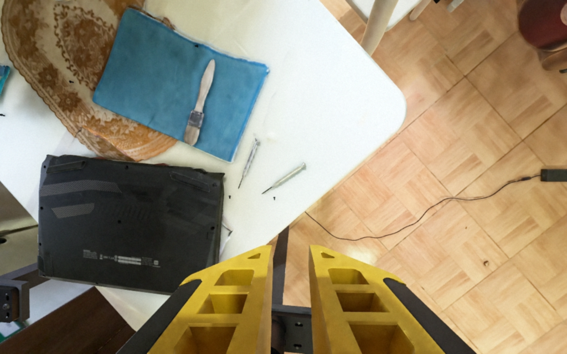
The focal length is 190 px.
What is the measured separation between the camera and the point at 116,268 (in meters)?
0.375

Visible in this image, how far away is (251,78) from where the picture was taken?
1.190 feet

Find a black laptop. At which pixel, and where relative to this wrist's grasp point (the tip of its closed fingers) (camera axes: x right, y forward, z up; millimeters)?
[76, 220], offset (-404, 286, -51)

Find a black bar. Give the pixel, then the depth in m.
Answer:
(546, 177), 0.991 m

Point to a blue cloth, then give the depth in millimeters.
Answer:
(156,67), 370 millimeters

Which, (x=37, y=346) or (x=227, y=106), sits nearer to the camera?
(x=227, y=106)

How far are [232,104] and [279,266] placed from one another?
17.87 inches

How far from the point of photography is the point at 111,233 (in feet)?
1.220

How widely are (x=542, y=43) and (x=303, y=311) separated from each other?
1.629 metres

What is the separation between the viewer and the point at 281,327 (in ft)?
1.147

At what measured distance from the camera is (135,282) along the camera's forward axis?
0.375 m

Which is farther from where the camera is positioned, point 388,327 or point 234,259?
point 234,259

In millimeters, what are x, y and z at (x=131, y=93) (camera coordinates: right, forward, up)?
(-293, 374, 162)

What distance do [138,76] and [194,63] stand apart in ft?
0.367

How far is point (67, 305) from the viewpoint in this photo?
804 mm

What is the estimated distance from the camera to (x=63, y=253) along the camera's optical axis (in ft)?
1.244

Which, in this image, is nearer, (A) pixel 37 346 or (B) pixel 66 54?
(B) pixel 66 54

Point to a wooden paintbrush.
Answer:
(204, 85)

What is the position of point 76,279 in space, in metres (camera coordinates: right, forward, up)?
(-0.408, 0.382, -0.202)

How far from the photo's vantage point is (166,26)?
364 millimetres

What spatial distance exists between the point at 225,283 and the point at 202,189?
0.316 m
